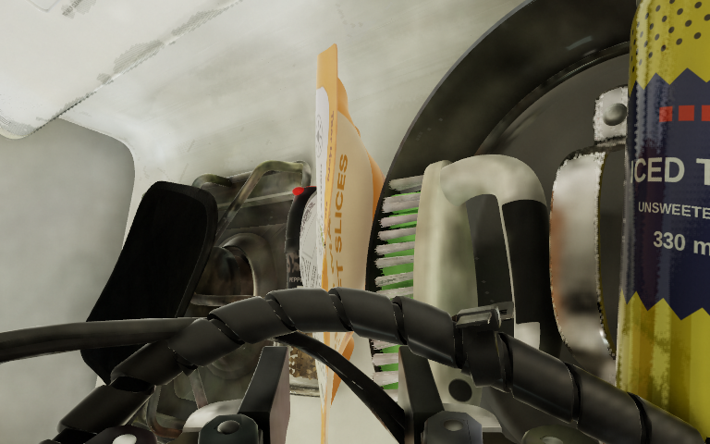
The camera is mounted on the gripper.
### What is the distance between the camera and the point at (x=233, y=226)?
Maybe 54.9 cm.

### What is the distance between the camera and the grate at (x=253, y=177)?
Maybe 43.4 cm.

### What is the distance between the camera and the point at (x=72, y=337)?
Maybe 12.2 cm.

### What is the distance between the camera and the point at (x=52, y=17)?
Maybe 36.7 cm.

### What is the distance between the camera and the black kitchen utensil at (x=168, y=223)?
Maybe 49.6 cm.

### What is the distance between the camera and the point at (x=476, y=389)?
Maybe 22.7 cm.

